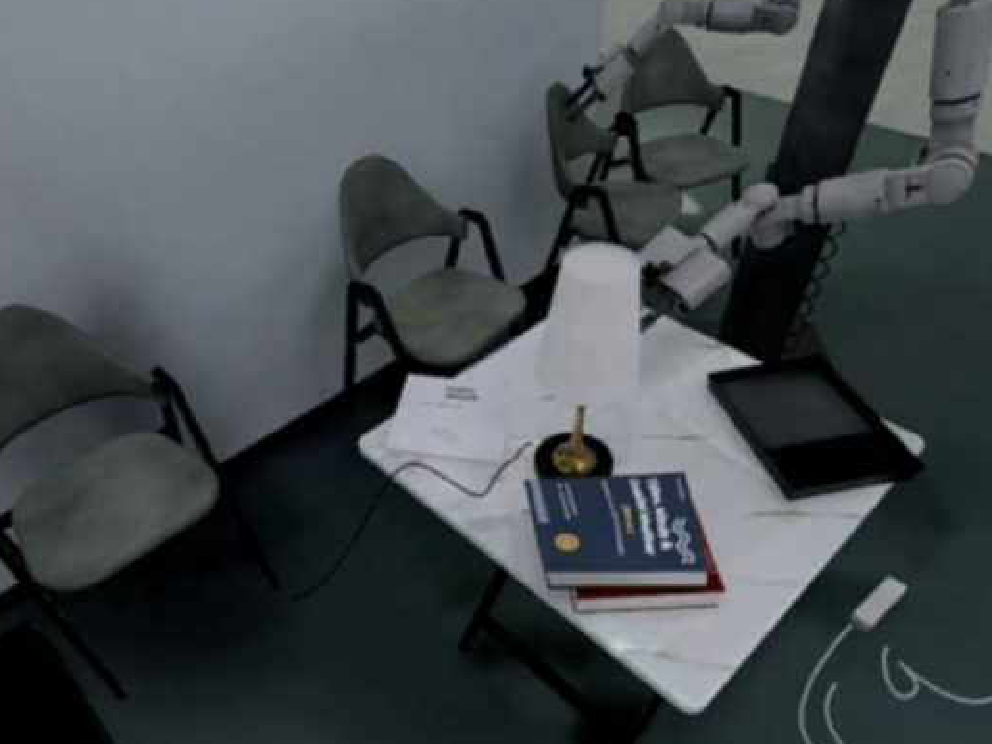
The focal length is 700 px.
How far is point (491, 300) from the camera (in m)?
2.088
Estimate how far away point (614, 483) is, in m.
1.059
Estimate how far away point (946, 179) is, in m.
1.079
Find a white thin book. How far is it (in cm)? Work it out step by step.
Location: (479, 433)
Edge pixels: (396, 409), (507, 425)
Apparent size = sqrt((507 - 396)**2 + (425 - 409)**2) = 112 px
Real size ~ 20.9 cm
Distance from the camera = focal length * real size / apparent size = 700 * 20.9 / 112 = 130.6 cm
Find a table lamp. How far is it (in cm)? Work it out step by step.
Location: (602, 347)
Edge pixels: (536, 360), (640, 360)
Apparent size = 640 - 536 = 104 px
Real size ~ 14.4 cm
Distance from the camera = focal length * real size / apparent size = 700 * 14.4 / 104 = 96.9 cm
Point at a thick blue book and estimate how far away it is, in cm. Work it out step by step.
Location: (660, 520)
Edge pixels: (536, 535), (699, 527)
Apparent size = sqrt((699 - 536)**2 + (535 - 527)**2) = 163 px
Real size ~ 23.1 cm
Distance from the camera = focal length * real size / apparent size = 700 * 23.1 / 163 = 99.2 cm
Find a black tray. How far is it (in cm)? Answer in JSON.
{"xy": [821, 454], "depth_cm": 116.6}
